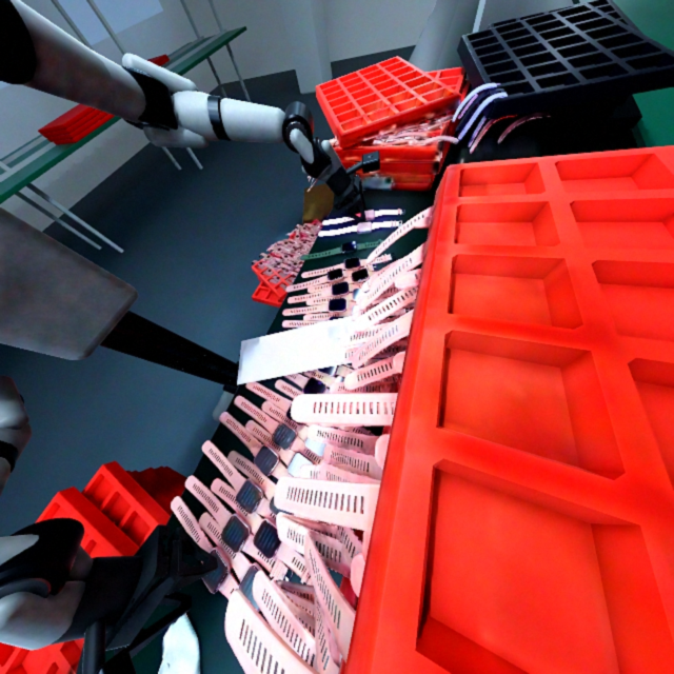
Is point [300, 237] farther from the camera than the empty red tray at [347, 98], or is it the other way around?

point [300, 237]

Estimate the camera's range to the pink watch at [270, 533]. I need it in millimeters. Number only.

319

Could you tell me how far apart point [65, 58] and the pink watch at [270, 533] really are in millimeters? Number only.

715

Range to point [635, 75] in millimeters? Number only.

389

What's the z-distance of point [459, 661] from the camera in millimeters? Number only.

65

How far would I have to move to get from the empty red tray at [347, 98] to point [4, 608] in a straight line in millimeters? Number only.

1180

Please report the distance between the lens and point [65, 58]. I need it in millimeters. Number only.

260

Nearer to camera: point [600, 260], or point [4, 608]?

point [600, 260]

